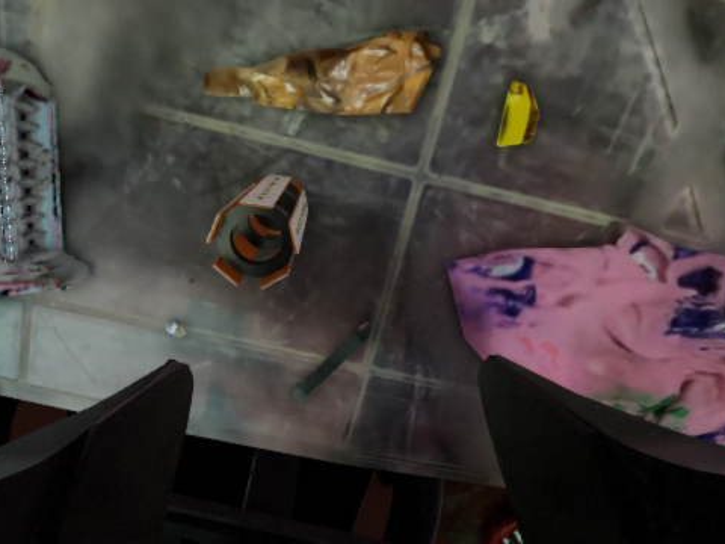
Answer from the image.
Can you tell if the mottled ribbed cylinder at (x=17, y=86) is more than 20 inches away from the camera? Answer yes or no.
No.
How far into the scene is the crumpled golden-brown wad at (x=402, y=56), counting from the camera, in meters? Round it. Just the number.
0.28
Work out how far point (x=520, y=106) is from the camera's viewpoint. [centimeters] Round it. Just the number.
30
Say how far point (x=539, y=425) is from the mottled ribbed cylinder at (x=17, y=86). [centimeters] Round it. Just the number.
31
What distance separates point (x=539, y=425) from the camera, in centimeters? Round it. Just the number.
11
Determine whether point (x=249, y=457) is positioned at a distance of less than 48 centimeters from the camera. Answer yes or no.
No.
